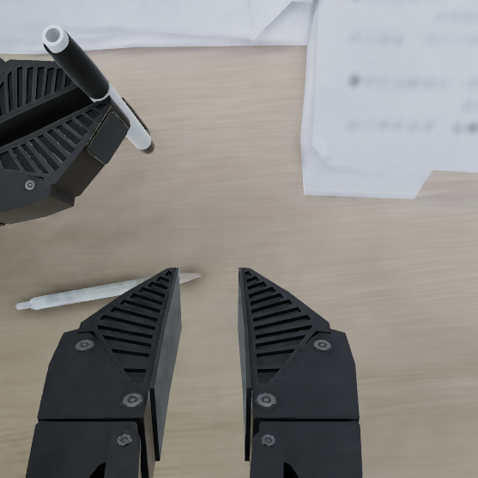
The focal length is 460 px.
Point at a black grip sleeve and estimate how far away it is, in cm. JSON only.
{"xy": [69, 63], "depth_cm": 16.8}
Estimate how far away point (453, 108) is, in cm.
32.5
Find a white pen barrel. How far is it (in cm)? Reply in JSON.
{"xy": [136, 130], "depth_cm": 24.2}
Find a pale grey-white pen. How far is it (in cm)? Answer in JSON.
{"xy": [91, 296], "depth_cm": 32.9}
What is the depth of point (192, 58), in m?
0.348
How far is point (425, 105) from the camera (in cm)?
32.6
